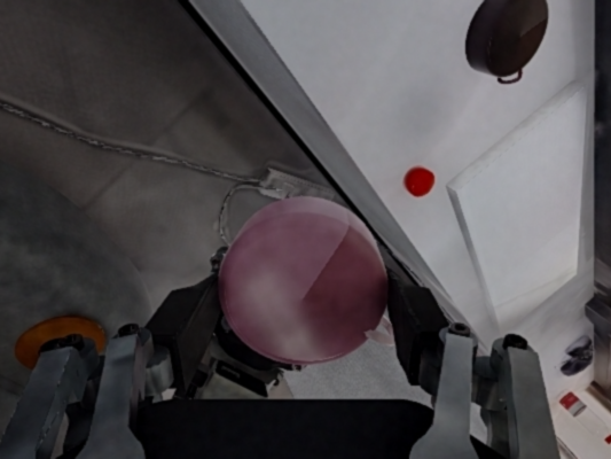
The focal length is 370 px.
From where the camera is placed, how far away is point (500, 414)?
0.304 ft

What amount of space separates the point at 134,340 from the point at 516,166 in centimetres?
46.3

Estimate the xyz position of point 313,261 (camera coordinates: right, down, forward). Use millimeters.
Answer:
(3, 12, 135)

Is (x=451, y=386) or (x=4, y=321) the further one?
(x=4, y=321)

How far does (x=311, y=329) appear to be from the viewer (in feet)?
0.476

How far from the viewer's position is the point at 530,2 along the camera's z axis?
300mm

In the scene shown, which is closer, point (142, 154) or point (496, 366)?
point (496, 366)

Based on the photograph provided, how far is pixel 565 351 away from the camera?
1.045 meters

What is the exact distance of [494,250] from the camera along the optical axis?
20.43 inches

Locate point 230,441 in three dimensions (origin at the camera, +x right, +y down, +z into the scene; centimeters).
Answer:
(-1.4, 3.9, 6.8)

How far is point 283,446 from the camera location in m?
0.066

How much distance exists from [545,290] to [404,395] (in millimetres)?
355

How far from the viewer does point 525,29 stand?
0.313 meters

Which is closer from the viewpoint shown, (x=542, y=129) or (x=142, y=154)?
(x=542, y=129)

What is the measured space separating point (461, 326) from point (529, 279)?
635 mm

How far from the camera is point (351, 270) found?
0.136 m

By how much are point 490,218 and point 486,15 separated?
0.248m

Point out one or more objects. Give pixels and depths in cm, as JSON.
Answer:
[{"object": "small clear bottle", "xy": [595, 422], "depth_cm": 127.0}, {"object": "white flat board", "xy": [539, 242], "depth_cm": 56.5}]
